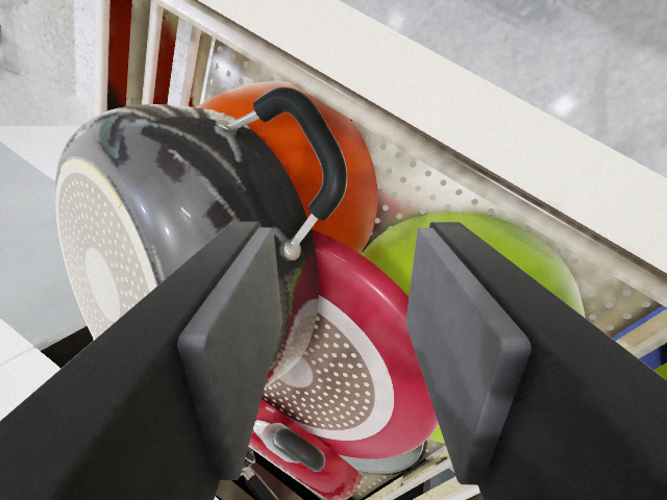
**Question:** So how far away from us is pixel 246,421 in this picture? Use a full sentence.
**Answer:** Along the camera's viewing axis, pixel 246,421 is 0.045 m out.

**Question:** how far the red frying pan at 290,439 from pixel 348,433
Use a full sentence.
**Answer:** The actual distance between the red frying pan at 290,439 and pixel 348,433 is close to 0.158 m.

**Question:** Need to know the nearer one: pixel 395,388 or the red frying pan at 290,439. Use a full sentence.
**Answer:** Between pixel 395,388 and the red frying pan at 290,439, the one closer to the camera is the red frying pan at 290,439.

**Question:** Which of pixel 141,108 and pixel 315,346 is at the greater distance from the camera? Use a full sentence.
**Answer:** From the camera's viewpoint, the farther of pixel 141,108 and pixel 315,346 is pixel 315,346.

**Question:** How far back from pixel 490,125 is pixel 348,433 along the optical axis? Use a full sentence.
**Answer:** Behind pixel 490,125, at a greater camera distance, sits pixel 348,433, by 0.169 m.

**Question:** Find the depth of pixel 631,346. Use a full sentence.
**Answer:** Seen from the camera, pixel 631,346 lies at a depth of 0.230 m.

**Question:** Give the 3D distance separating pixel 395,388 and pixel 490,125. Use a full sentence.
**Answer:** The straight-line distance between pixel 395,388 and pixel 490,125 is 0.184 m.

